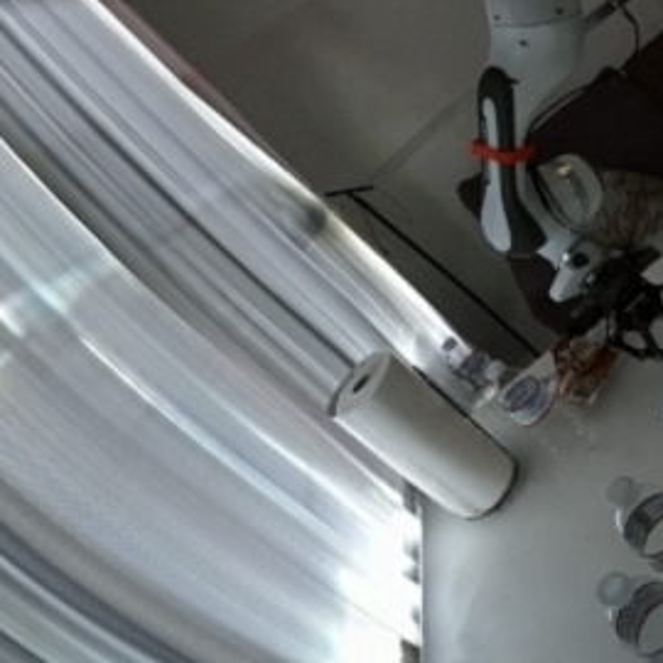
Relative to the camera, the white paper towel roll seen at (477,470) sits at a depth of 82.0 cm.
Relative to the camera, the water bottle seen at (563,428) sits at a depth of 74.2 cm.
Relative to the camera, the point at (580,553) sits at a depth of 62.7 cm.
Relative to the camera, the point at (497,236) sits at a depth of 70.3 cm.
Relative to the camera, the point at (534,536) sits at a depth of 72.4 cm.
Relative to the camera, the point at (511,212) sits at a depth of 66.6 cm.
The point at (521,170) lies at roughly 64.1 cm from the camera.
